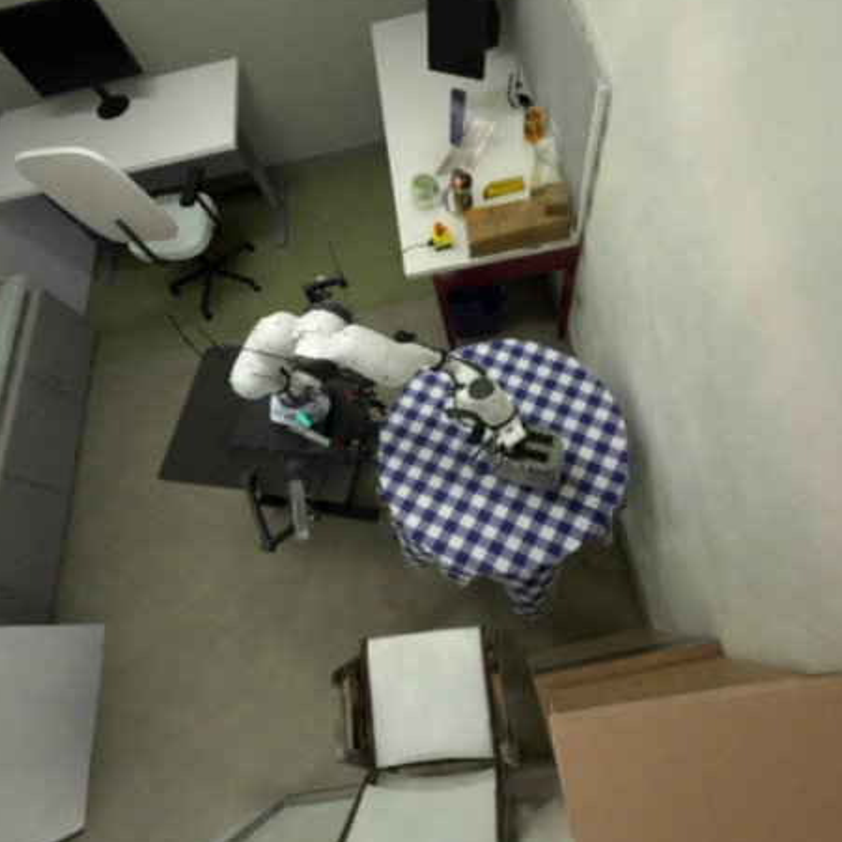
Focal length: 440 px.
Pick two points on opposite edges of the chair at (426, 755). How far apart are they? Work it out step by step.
Actual span ≈ 56.7 cm
Endpoints: (336, 753), (518, 758)
Span in the image = √((518 - 336)² + (758 - 753)²) = 182 px
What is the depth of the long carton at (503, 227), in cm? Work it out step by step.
Actual span ≈ 43.5 cm
Endpoints: (466, 235), (569, 214)
Span in the image = √((569 - 466)² + (235 - 214)²) = 105 px
Depth = focal length · actual span / span in the image = 440 · 43.5 / 105 = 182.3 cm
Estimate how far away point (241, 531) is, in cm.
242.4
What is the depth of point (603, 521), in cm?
147.6
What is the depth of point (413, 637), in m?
1.599
